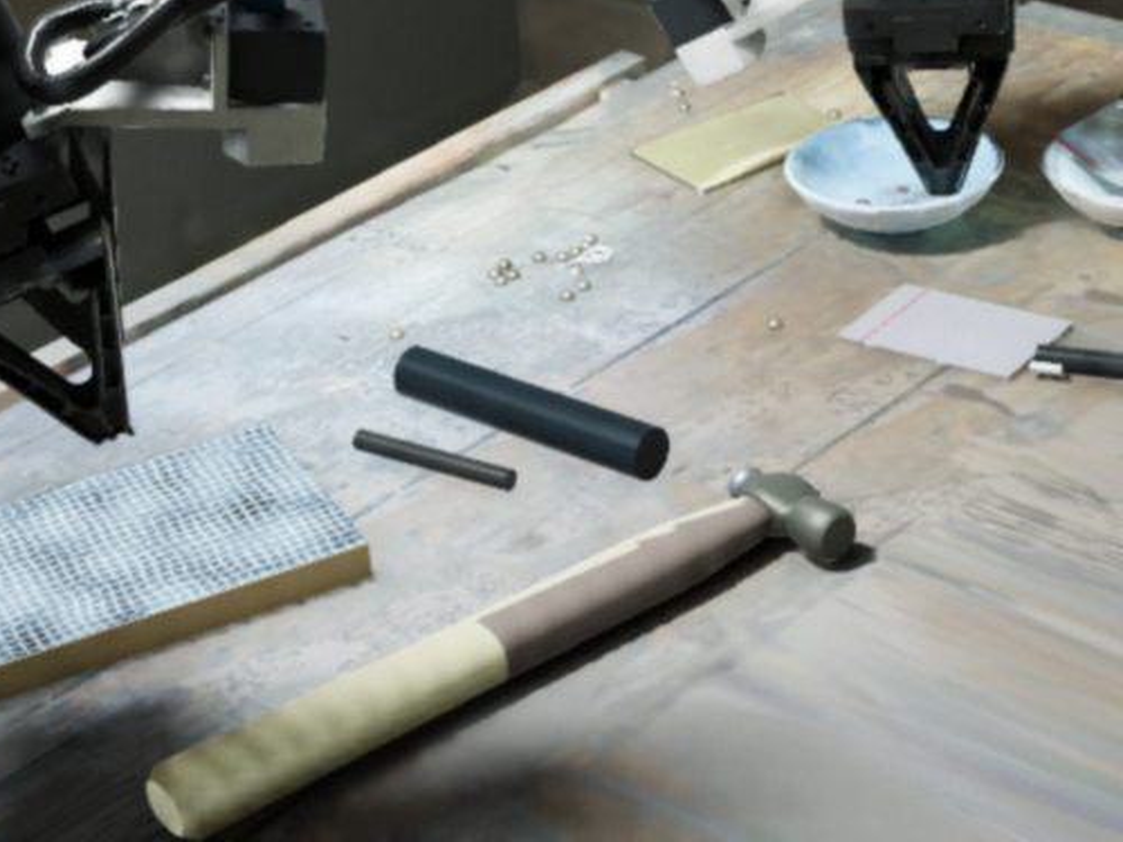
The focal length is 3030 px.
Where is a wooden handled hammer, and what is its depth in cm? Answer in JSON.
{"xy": [508, 641], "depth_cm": 100.2}
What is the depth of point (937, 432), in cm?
112.7
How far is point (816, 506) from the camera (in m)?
1.052
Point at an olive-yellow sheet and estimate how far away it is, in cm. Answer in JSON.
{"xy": [695, 151], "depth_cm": 136.2}
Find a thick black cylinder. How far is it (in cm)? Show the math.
Position in the image: (607, 436)
Opposite edges: (522, 437), (540, 386)
Apparent size = sqrt((540 - 522)^2 + (437 - 386)^2) = 54 px
True size ≈ 2.0 cm
Depth = focal length * true size / apparent size = 3030 * 2.0 / 54 = 112.2 cm
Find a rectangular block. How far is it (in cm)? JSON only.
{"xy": [77, 569], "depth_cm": 107.9}
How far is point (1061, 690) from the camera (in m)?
0.974
